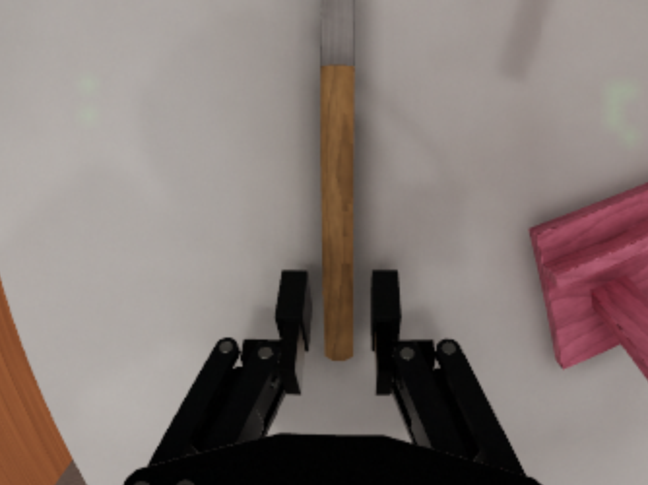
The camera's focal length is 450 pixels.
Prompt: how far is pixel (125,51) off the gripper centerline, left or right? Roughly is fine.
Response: left by 0.08 m

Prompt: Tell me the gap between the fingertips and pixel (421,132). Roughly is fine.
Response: roughly 0.05 m

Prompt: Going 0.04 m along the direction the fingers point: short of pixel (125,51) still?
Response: yes

